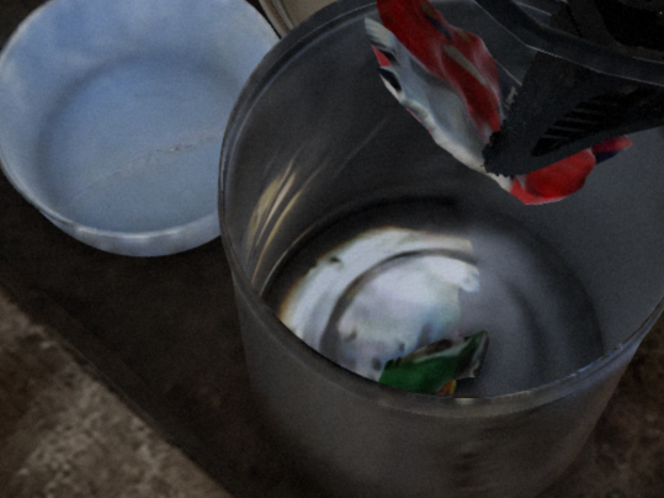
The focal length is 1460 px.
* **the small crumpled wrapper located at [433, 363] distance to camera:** 0.67m
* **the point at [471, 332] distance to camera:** 0.69m
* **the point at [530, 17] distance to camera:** 0.35m
